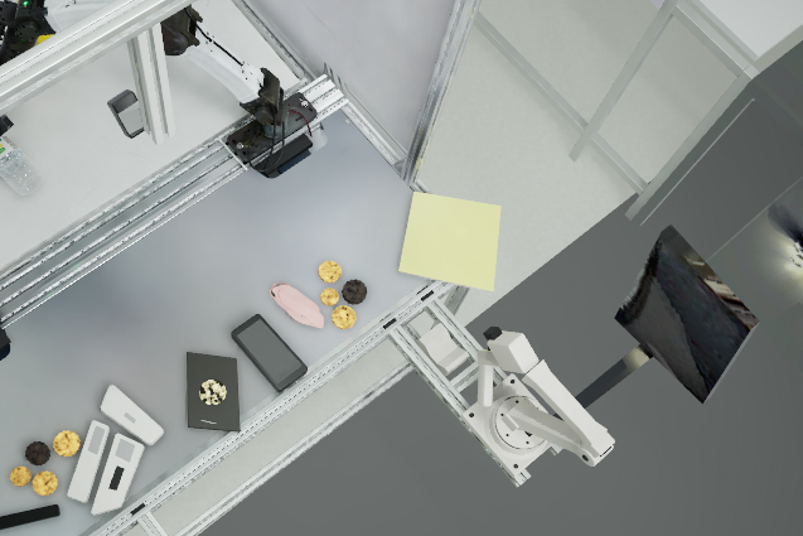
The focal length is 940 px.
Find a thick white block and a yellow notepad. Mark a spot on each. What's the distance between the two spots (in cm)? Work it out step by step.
Thick white block: at (124, 407), depth ≈ 179.9 cm
Yellow notepad: at (441, 247), depth ≈ 196.1 cm
Gap across the image ≈ 71.1 cm
Depth gap = 196.1 - 179.9 = 16.2 cm
Total distance = sqrt(gap across the image^2 + depth gap^2) = sqrt(71.1^2 + 16.2^2) = 72.9 cm
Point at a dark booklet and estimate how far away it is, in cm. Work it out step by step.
Location: (207, 382)
Edge pixels: (211, 355), (214, 429)
Apparent size = sqrt((214 - 211)^2 + (429 - 355)^2) = 74 px
Real size ≈ 15.0 cm
Distance = focal length * real size / apparent size = 940 * 15.0 / 74 = 190.5 cm
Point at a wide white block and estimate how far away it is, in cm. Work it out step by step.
Location: (127, 455)
Edge pixels: (106, 512), (130, 439)
Apparent size = sqrt((130 - 106)^2 + (512 - 439)^2) = 77 px
Real size ≈ 14.3 cm
Distance = focal length * real size / apparent size = 940 * 14.3 / 77 = 174.6 cm
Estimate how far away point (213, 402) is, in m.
1.827
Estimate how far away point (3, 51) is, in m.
1.783
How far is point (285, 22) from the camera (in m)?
2.112
